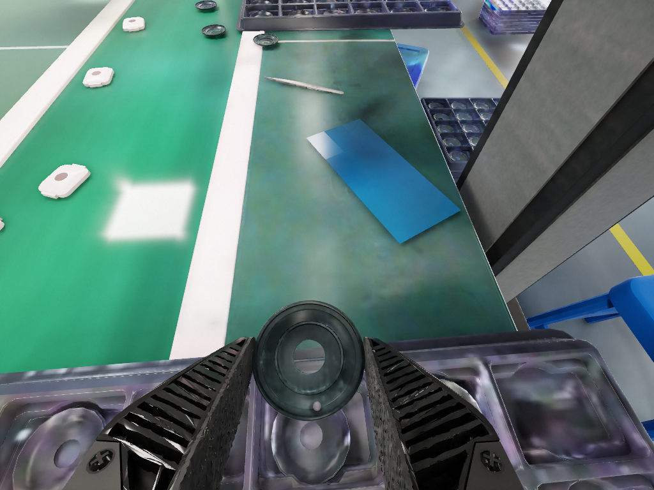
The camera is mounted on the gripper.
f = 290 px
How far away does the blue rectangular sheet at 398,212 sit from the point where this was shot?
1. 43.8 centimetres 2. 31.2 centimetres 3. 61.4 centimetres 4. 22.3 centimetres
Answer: 2. 31.2 centimetres
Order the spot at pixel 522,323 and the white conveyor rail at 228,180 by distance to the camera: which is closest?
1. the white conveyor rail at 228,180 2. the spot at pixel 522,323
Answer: 1. the white conveyor rail at 228,180
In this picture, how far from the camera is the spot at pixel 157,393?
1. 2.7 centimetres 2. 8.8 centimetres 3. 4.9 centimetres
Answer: 2. 8.8 centimetres
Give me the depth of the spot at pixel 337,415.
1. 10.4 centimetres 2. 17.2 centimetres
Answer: 2. 17.2 centimetres
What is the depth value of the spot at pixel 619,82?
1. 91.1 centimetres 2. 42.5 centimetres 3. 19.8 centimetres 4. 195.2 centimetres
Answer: 3. 19.8 centimetres
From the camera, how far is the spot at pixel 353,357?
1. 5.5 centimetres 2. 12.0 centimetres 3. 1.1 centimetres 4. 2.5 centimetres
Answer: 2. 12.0 centimetres
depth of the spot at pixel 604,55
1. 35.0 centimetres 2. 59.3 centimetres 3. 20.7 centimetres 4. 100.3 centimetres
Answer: 3. 20.7 centimetres
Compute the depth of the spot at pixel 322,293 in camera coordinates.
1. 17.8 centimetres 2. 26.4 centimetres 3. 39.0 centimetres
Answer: 2. 26.4 centimetres
